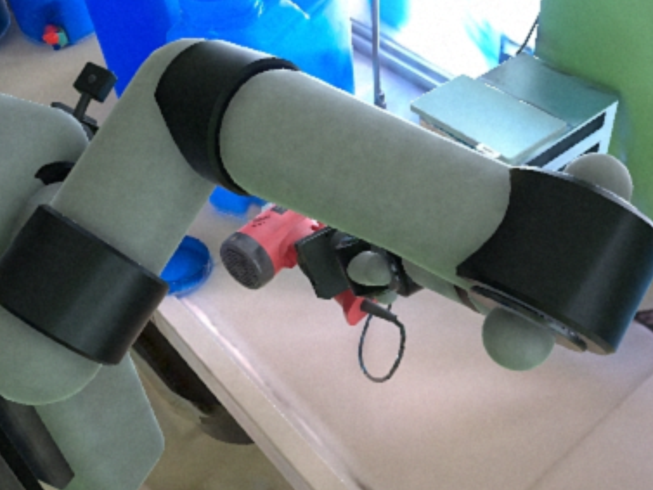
Prompt: What's the depth to the spot at pixel (489, 234)?
(A) 0.257 meters (B) 0.180 meters (C) 0.366 meters (D) 0.126 meters
Response: C

Prompt: I'd like the distance from the camera to the spot at pixel (290, 82).
(A) 0.436 meters (B) 0.901 meters
Response: A

Prompt: How much distance separates the camera from the spot at pixel (397, 220)?
(A) 0.388 meters (B) 0.684 meters
Response: A

Prompt: Ranking the spot at pixel (440, 141) and the spot at pixel (539, 165) by distance from the camera, which comes out farther?
(A) the spot at pixel (440, 141) (B) the spot at pixel (539, 165)
Response: B

Prompt: Work out how far the spot at pixel (234, 66) is from the camera's viewpoint.
(A) 0.280 meters (B) 0.450 meters
Response: B

Prompt: Using depth, how far is the spot at pixel (397, 220) from the spot at pixel (78, 380)?
(A) 0.135 meters (B) 0.221 meters
Response: B

Prompt: How much distance separates the camera from the spot at pixel (78, 380)?
(A) 0.272 meters (B) 0.158 meters (C) 0.469 meters
Response: C

